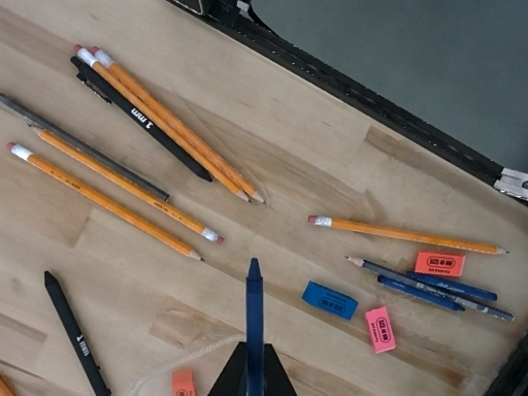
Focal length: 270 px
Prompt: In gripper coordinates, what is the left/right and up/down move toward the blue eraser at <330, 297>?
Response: right: 2.6 inches; down: 1.9 inches

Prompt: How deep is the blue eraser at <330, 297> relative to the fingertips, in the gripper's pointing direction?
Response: 4.2 inches

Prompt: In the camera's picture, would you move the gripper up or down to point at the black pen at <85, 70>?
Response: up

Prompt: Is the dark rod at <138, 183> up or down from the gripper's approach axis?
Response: up

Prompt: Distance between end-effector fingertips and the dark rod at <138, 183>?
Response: 6.5 inches

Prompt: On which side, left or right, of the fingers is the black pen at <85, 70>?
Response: left

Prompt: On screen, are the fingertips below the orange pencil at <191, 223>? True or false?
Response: true

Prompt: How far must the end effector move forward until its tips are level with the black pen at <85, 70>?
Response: 5.0 inches

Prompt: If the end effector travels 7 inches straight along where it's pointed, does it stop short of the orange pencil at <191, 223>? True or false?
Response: false

